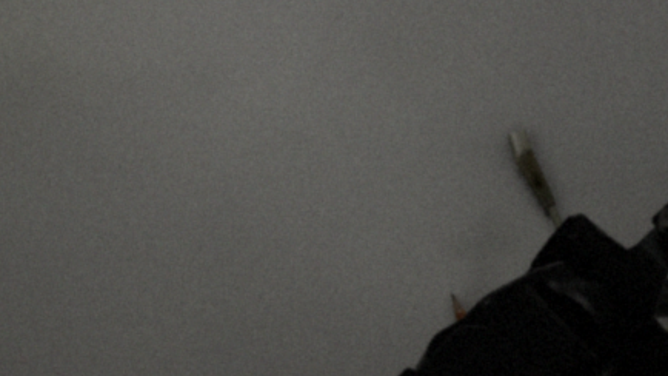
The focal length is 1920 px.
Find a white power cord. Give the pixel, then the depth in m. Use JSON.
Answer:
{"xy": [541, 191], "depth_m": 1.302}

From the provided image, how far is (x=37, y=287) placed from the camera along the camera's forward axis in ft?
4.391

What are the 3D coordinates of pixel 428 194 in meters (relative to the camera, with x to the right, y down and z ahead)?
(0.065, 0.005, 1.324)

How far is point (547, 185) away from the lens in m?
1.304

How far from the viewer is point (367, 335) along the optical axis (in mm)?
1295

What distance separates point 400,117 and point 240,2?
0.150m

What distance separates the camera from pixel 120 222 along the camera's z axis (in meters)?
1.347

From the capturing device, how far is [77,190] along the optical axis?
1.360 meters

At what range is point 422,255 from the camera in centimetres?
130.9

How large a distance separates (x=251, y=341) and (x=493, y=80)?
24.8 centimetres

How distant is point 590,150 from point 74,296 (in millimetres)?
369

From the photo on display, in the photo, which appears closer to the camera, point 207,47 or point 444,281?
point 444,281

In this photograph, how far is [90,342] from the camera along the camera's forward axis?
1.319m

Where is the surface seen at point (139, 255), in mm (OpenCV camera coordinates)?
(-135, 46, 1337)

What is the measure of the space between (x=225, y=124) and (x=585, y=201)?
0.260m

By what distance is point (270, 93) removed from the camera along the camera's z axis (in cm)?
136.6
